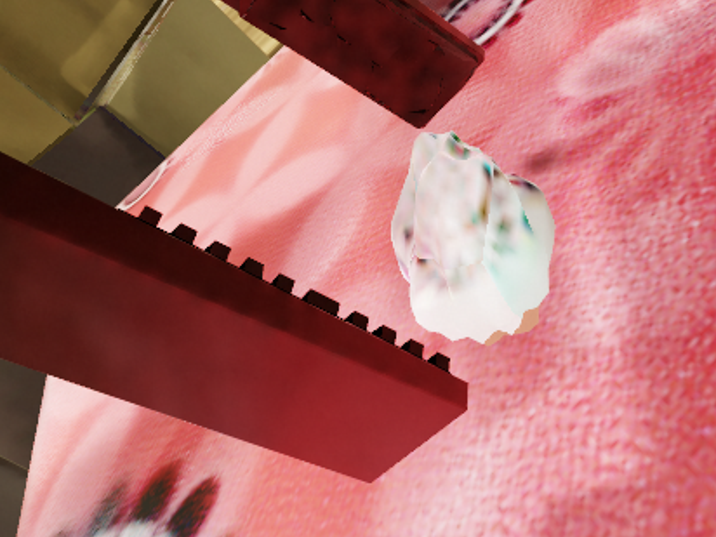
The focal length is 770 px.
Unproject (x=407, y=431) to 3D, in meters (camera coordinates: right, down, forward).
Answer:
(0.007, 0.020, 0.097)

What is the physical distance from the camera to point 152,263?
0.081 metres

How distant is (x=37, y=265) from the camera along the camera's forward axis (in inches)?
3.14

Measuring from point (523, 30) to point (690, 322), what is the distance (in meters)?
0.122

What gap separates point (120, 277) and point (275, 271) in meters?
0.139

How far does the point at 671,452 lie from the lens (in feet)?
0.324

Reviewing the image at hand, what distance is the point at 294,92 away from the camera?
313 millimetres

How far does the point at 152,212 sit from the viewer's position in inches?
3.37

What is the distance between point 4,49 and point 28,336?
54.0 centimetres

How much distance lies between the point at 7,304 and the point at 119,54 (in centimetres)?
62.7

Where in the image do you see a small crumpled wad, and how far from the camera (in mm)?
[475, 256], 127 mm

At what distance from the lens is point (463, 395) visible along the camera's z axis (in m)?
0.093

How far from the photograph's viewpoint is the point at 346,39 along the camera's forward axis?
0.149 metres

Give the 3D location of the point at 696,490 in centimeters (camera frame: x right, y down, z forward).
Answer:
(4.2, 2.8, 9.3)

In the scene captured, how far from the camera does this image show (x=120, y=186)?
63.6cm
